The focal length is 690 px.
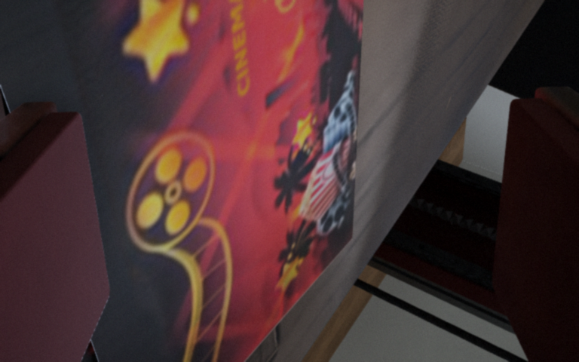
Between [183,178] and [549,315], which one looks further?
[183,178]

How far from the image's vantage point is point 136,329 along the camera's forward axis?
0.132 metres

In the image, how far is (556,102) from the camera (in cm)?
6.8

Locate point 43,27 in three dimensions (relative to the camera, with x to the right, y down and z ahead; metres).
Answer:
(-0.032, -0.020, 0.089)

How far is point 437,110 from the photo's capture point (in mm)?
278

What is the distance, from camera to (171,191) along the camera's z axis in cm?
12.5

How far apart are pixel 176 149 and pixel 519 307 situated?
0.228ft

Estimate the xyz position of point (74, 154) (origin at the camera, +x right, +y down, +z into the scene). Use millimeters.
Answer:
(-22, -3, 71)

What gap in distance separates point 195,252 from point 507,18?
229 mm

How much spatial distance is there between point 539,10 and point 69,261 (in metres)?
1.514

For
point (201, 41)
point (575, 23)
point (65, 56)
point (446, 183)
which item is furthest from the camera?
point (575, 23)

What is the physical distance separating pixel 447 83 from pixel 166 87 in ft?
0.605

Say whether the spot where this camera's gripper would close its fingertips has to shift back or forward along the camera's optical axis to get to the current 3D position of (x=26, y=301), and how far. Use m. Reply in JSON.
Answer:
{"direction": "back", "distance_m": 0.020}

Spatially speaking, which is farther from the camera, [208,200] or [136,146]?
[208,200]

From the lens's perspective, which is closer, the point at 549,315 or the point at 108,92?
the point at 549,315

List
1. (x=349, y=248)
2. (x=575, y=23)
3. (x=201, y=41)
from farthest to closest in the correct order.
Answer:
(x=575, y=23) > (x=349, y=248) > (x=201, y=41)

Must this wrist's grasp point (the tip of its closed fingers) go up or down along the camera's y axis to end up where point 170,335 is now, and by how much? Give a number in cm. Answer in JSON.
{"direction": "down", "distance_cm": 3.0}

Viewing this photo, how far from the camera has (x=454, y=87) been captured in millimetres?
286

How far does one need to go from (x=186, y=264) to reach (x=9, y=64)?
0.062m

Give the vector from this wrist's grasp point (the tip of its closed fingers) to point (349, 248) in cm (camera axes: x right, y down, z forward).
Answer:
(2.1, 2.2, 17.3)

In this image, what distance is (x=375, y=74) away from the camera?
0.703ft

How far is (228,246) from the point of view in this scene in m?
0.150

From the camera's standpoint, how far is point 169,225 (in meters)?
0.129

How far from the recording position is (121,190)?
0.373 ft

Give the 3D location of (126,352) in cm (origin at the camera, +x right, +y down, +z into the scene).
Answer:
(-3.1, 3.3, 13.2)

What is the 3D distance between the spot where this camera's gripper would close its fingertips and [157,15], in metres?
0.044

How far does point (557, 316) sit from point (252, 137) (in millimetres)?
89
